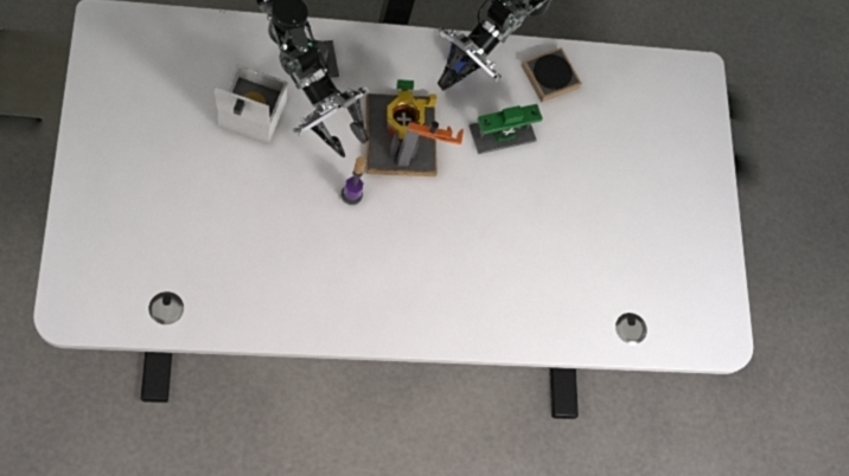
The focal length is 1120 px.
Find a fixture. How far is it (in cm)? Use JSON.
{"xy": [408, 143], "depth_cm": 227.7}
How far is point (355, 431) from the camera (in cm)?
293.0
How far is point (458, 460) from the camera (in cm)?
294.1
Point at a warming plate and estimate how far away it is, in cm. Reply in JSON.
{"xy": [556, 65], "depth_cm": 251.4}
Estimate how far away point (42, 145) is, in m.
3.092
